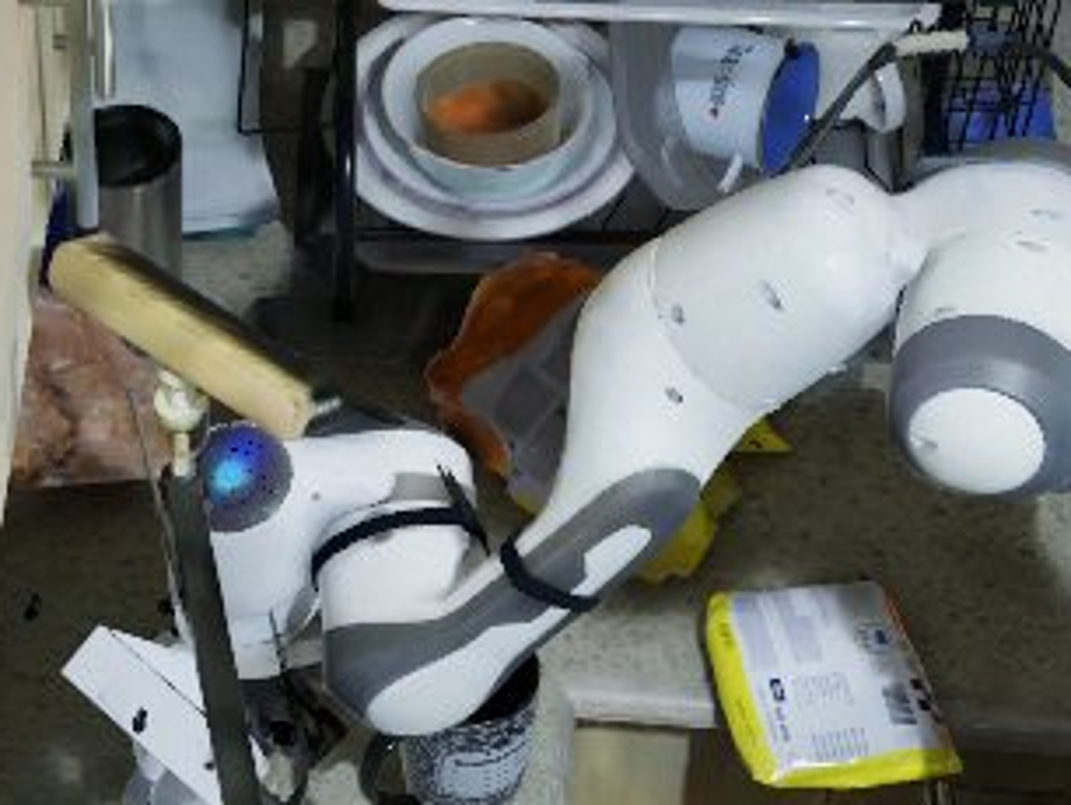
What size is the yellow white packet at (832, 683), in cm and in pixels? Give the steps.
Actual size ≈ 13.5 cm
Edges: (721, 700), (923, 671)
Size in the image = √((923 − 721)² + (700 − 671)²) = 204 px
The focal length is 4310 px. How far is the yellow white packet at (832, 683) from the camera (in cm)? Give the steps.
Distance = focal length × actual size ÷ size in the image = 4310 × 13.5 ÷ 204 = 285.2 cm
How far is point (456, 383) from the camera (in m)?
2.86
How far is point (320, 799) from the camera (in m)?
2.81
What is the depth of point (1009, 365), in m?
2.13
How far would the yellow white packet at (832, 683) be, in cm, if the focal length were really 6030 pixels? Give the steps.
Distance = focal length × actual size ÷ size in the image = 6030 × 13.5 ÷ 204 = 399.0 cm
